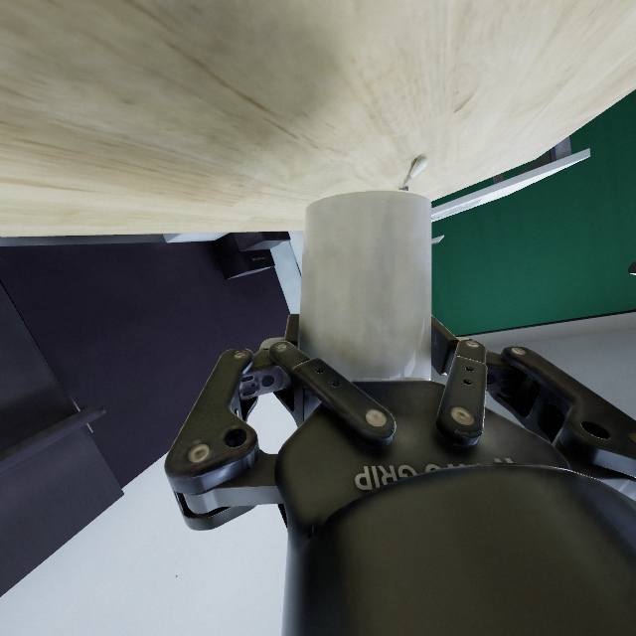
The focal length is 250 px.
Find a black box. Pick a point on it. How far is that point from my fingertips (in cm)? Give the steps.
Where the fingertips would meet: at (357, 320), depth ~ 17.2 cm
Black box: at (233, 268), depth ~ 92.3 cm
Forward = object depth - fingertip depth = 92.3 - 17.2 = 75.1 cm
Right of the fingertips ~ -34.0 cm
Down from the fingertips ~ -18.3 cm
Distance = sqrt(forward**2 + right**2 + down**2) = sqrt(75.1**2 + (-34.0)**2 + (-18.3)**2) = 84.4 cm
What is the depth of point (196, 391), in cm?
79.9
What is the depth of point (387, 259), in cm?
11.1
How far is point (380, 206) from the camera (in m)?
0.108
